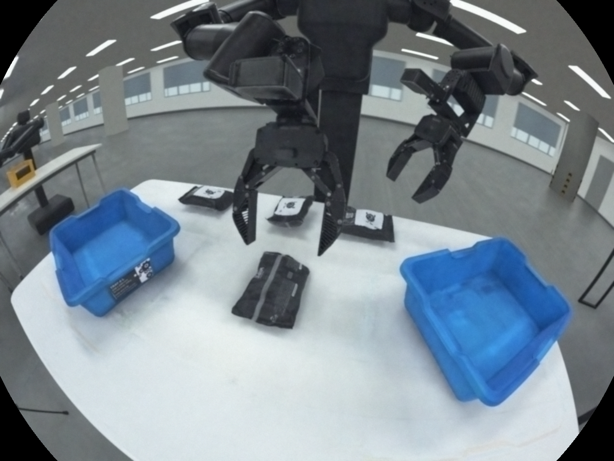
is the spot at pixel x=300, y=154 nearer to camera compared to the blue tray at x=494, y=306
yes

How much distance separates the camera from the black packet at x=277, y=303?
305 millimeters

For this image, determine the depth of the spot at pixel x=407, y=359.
264 millimeters

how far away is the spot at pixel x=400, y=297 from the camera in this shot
356 millimeters

